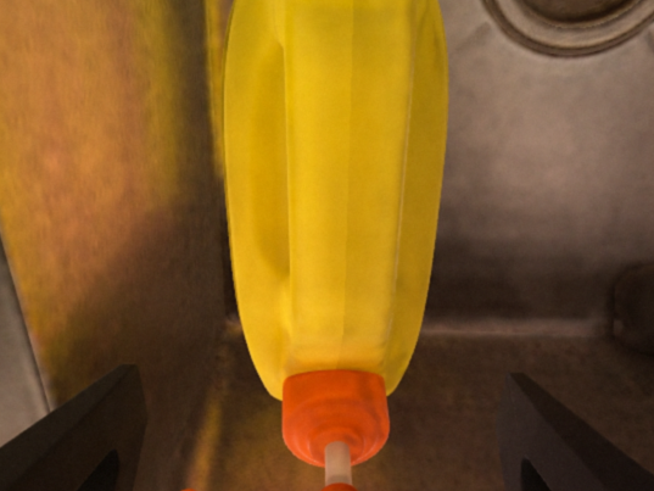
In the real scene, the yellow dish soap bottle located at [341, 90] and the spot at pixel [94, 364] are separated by 12.9 cm, point to point.
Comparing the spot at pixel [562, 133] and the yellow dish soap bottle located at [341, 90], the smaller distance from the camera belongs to the yellow dish soap bottle located at [341, 90].
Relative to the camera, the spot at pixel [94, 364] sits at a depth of 18.6 cm.
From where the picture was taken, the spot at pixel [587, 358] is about 38.9 cm away.
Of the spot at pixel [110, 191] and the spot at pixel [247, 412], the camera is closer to the spot at pixel [110, 191].
